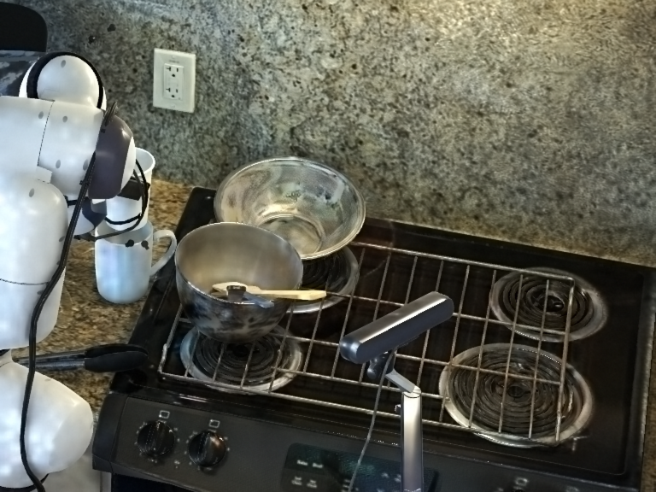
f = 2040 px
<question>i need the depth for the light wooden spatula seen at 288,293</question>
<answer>3.01 m</answer>
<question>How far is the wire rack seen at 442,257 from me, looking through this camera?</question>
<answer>3.34 m</answer>
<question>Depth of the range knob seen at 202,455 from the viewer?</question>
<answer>2.97 m</answer>
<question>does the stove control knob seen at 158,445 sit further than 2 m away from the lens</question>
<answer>yes</answer>
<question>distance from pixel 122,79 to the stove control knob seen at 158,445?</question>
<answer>0.72 m</answer>
